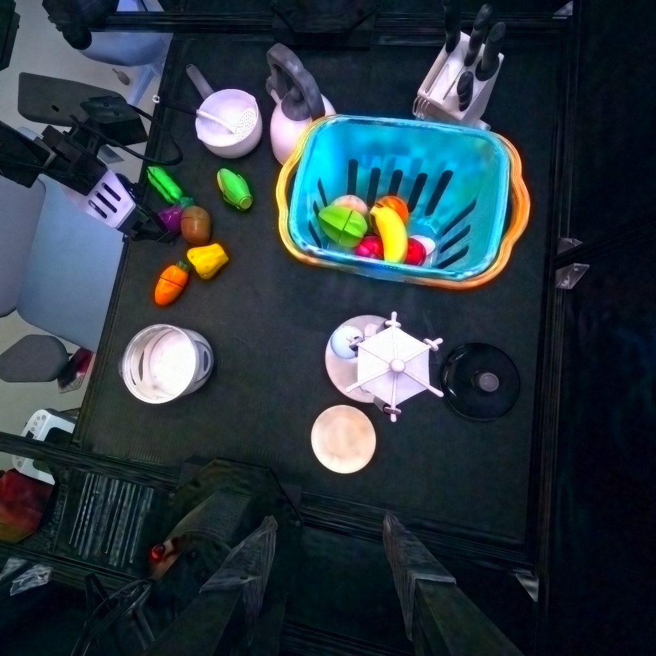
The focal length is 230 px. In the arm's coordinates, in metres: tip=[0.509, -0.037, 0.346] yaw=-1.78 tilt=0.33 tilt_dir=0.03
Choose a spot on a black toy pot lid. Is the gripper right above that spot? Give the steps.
Black toy pot lid: at (478, 377)
Where the gripper would land: (342, 395)
Offset right in the image ≈ 0.198 m
Offset up in the image ≈ 0.033 m
Image right, in the arm's axes = (cos(yaw), sin(yaw)) = (cos(-1.78), sin(-1.78)) = (-0.208, -0.978)
Image up, in the arm's axes = (-sin(yaw), cos(yaw)) = (0.978, -0.208)
Move = offset right · image right + offset up · image up = 0.198 · (-0.208, -0.978) + 0.033 · (0.978, -0.208) = (-0.009, -0.201) m
Target = tip + move = (0.509, -0.037) + (-0.009, -0.201) = (0.500, -0.238) m
Distance to move = √((-0.009)² + (-0.201)²) = 0.201 m
Lined up (within 0.02 m)? 0.201 ≥ 0.02, so no
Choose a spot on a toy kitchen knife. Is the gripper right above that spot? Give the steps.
Toy kitchen knife: at (478, 38)
Where the gripper would land: (342, 395)
Offset right in the image ≈ 0.150 m
Offset up in the image ≈ 0.401 m
Image right, in the arm's axes = (cos(yaw), sin(yaw)) = (cos(-1.78), sin(-1.78)) = (-0.208, -0.978)
Image up, in the arm's axes = (-sin(yaw), cos(yaw)) = (0.978, -0.208)
Move = offset right · image right + offset up · image up = 0.150 · (-0.208, -0.978) + 0.401 · (0.978, -0.208) = (0.361, -0.230) m
Target = tip + move = (0.509, -0.037) + (0.361, -0.230) = (0.870, -0.267) m
Distance to move = √(0.361² + (-0.230)²) = 0.428 m
Lined up (within 0.02 m)? 0.428 ≥ 0.02, so no
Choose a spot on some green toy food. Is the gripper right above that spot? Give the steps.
Green toy food: at (328, 224)
Where the gripper would land: (342, 395)
Offset right in the image ≈ -0.017 m
Offset up in the image ≈ 0.257 m
Image right, in the arm's axes = (cos(yaw), sin(yaw)) = (cos(-1.78), sin(-1.78)) = (-0.208, -0.978)
Image up, in the arm's axes = (-sin(yaw), cos(yaw)) = (0.978, -0.208)
Move = offset right · image right + offset up · image up = -0.017 · (-0.208, -0.978) + 0.257 · (0.978, -0.208) = (0.255, -0.037) m
Target = tip + move = (0.509, -0.037) + (0.255, -0.037) = (0.764, -0.074) m
Distance to move = √(0.255² + (-0.037)²) = 0.258 m
Lined up (within 0.02 m)? 0.258 ≥ 0.02, so no
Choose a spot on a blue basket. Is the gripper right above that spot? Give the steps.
Blue basket: at (471, 164)
Where the gripper would land: (342, 395)
Offset right in the image ≈ 0.167 m
Offset up in the image ≈ 0.305 m
Image right, in the arm's axes = (cos(yaw), sin(yaw)) = (cos(-1.78), sin(-1.78)) = (-0.208, -0.978)
Image up, in the arm's axes = (-sin(yaw), cos(yaw)) = (0.978, -0.208)
Move = offset right · image right + offset up · image up = 0.167 · (-0.208, -0.978) + 0.305 · (0.978, -0.208) = (0.264, -0.227) m
Target = tip + move = (0.509, -0.037) + (0.264, -0.227) = (0.773, -0.264) m
Distance to move = √(0.264² + (-0.227)²) = 0.348 m
Lined up (within 0.02 m)? 0.348 ≥ 0.02, so no
